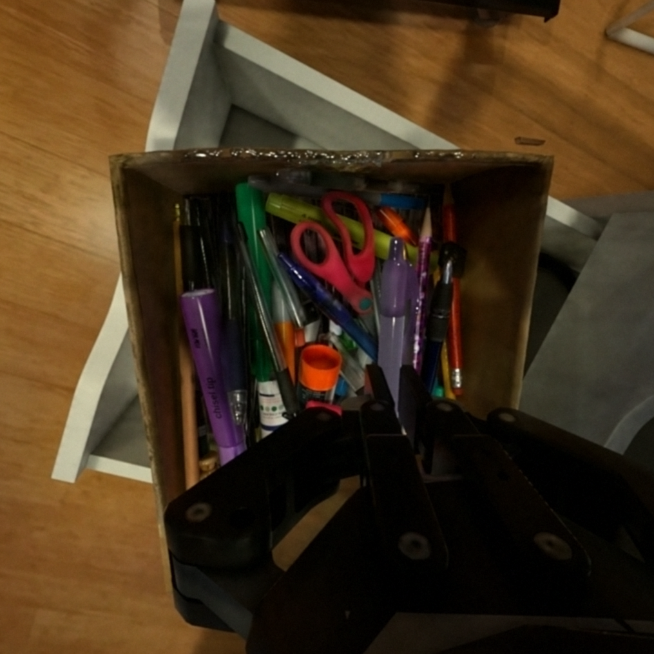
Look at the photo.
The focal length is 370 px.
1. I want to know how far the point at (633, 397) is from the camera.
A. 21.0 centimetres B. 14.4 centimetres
A. 21.0 centimetres
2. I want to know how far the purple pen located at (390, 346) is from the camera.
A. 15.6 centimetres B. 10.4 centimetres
A. 15.6 centimetres
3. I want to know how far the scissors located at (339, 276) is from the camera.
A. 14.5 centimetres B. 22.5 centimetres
B. 22.5 centimetres
